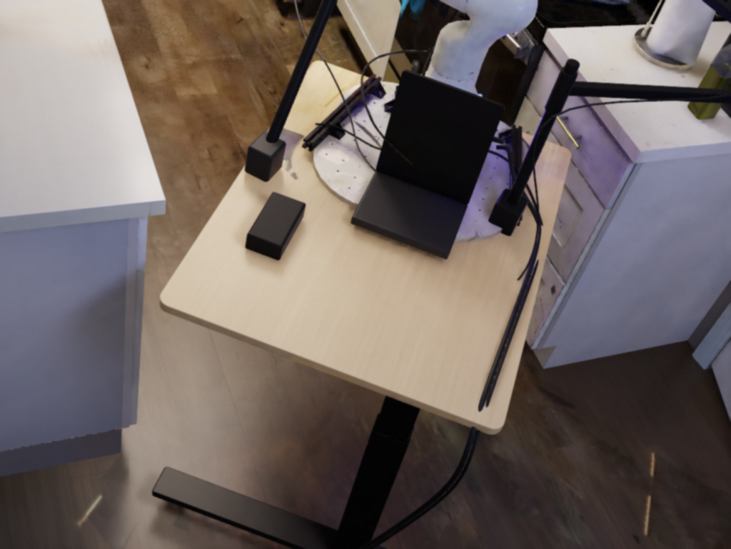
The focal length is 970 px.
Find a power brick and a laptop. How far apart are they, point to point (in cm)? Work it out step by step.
Power brick: pixel (276, 231), depth ≈ 191.0 cm
Laptop: pixel (427, 221), depth ≈ 203.2 cm
Offset in the image plane ≈ 30.6 cm
Depth offset = 203.2 - 191.0 = 12.2 cm
Distance = sqrt(offset in the image plane^2 + depth offset^2) = sqrt(30.6^2 + 12.2^2) = 32.9 cm
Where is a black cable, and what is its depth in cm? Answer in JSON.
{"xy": [532, 277], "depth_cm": 202.2}
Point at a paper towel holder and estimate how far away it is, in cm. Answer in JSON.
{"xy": [657, 61], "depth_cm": 250.5}
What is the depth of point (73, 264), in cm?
190.9
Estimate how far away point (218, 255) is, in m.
1.89
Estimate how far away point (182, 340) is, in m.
2.76
